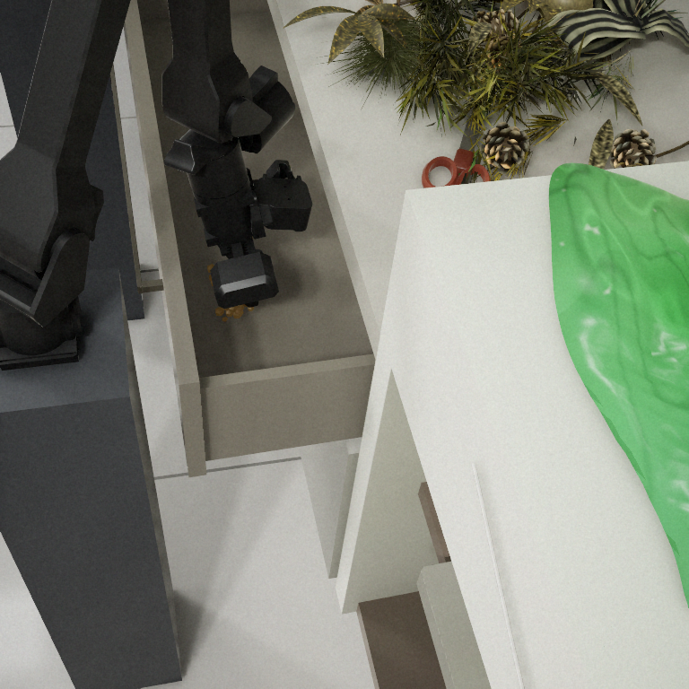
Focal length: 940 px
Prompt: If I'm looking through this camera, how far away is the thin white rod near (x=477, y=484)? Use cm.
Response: About 58.8 cm

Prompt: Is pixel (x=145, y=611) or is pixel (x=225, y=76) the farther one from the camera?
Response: Pixel (x=145, y=611)

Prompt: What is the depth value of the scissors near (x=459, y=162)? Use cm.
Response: About 94.1 cm

